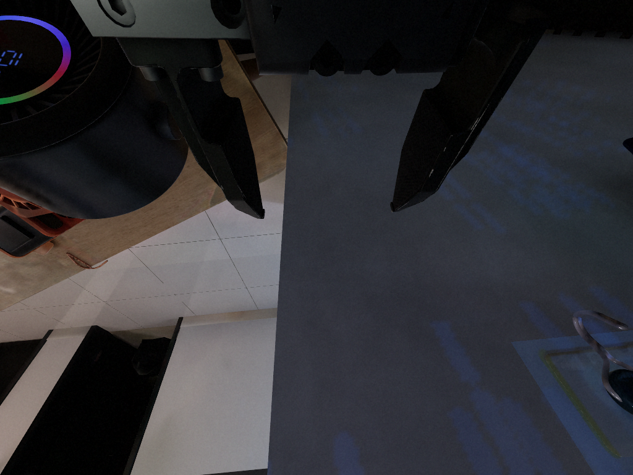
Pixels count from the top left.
deeper object, the spot at <12, 185> vs the spot at <379, 93> = spot at <379, 93>
the spot at <511, 224> camera range (inches) = 8
viewer distance to the spot at <407, 382> (inches) = 5
